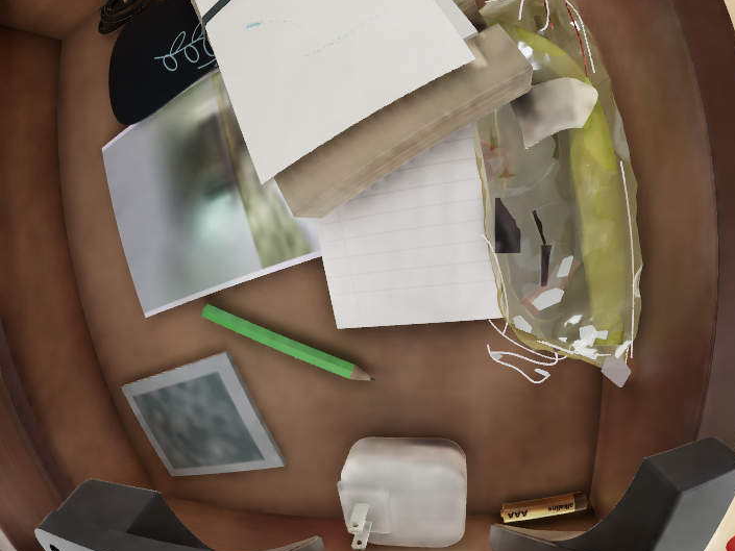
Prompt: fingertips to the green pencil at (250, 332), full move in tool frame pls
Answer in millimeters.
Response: 70 mm left, 79 mm up, 49 mm forward

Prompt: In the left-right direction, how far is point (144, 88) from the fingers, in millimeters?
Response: 130 mm left

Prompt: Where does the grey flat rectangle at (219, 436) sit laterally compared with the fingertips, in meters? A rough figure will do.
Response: 0.10 m left

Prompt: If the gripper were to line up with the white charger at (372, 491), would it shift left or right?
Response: left

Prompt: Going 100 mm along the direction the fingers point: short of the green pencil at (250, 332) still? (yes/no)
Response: no

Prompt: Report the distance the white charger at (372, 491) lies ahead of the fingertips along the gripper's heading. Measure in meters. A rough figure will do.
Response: 0.02 m

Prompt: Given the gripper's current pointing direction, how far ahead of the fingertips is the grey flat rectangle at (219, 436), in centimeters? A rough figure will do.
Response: 6 cm

